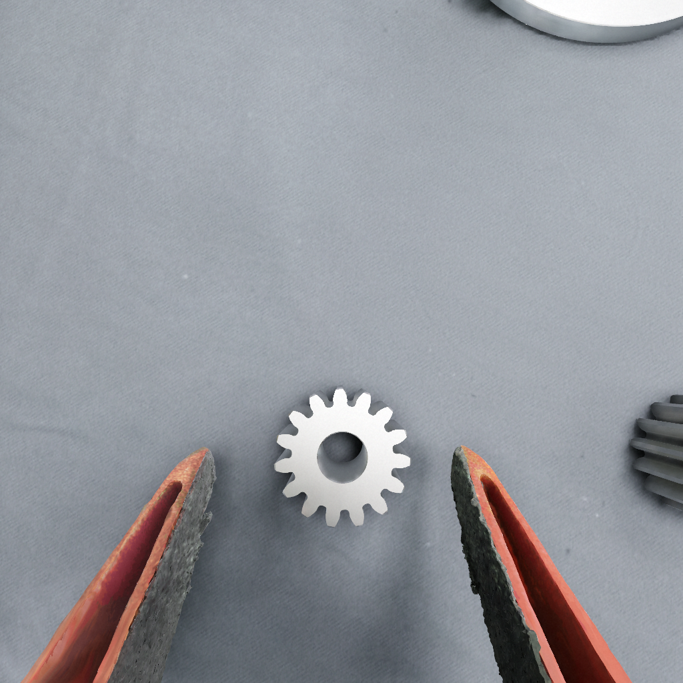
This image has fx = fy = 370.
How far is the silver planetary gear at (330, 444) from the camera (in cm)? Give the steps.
True span: about 4.1 cm
Edge pixels: (296, 407), (386, 505)
Apparent span = sqrt((386 - 296)^2 + (505 - 407)^2) = 133 px
Distance from the camera = focal length * true span / apparent span = 370 * 4.1 / 133 = 11.4 cm
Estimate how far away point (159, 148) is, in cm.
14.8
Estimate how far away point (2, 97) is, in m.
0.150
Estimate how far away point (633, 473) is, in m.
0.136
